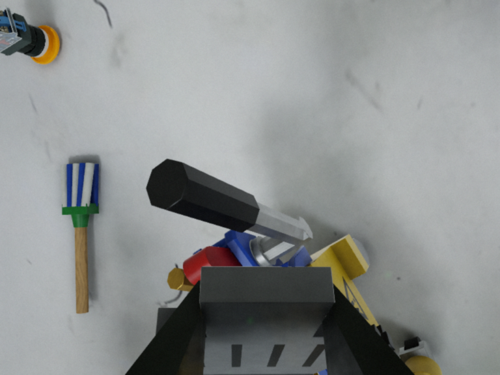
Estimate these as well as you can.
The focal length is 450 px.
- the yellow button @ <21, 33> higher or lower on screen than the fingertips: higher
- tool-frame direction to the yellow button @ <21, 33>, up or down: down
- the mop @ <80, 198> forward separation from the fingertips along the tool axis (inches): 12.1
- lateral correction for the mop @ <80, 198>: left
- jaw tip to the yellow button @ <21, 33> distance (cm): 43.6
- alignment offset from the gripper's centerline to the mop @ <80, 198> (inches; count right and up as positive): -7.0, -6.6
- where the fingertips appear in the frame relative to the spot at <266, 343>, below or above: above
